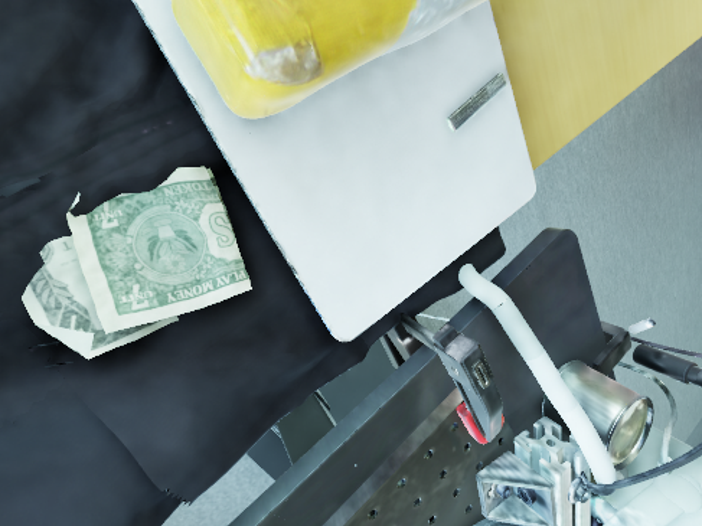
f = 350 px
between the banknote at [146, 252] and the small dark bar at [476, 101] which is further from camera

The small dark bar.

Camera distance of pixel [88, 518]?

0.167 m.

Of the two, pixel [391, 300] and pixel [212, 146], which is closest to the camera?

Pixel [212, 146].

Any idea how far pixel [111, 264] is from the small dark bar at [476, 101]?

0.227 m.

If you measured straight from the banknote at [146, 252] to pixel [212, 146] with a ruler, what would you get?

0.059 m.

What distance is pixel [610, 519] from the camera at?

0.291 m.

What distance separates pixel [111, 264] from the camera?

0.160 m.

